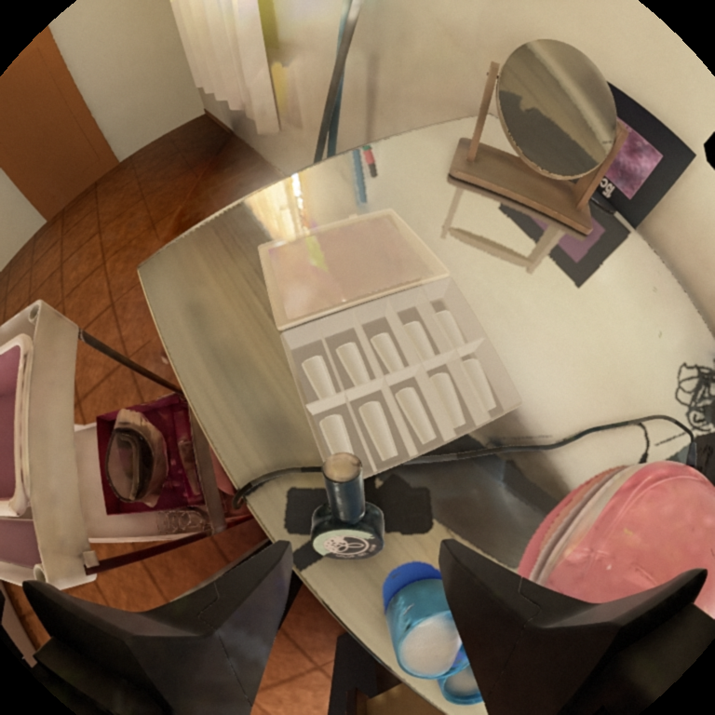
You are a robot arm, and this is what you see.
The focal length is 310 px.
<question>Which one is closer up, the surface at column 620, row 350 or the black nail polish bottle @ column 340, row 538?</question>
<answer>The black nail polish bottle @ column 340, row 538</answer>
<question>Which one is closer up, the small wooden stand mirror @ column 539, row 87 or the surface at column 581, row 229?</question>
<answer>The small wooden stand mirror @ column 539, row 87</answer>
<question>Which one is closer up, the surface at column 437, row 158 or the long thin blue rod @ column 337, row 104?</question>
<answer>The surface at column 437, row 158</answer>
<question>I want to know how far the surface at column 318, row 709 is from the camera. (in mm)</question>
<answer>631mm</answer>
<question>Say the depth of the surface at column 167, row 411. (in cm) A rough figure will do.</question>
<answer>45cm</answer>
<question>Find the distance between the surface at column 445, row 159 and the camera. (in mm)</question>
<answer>327mm</answer>
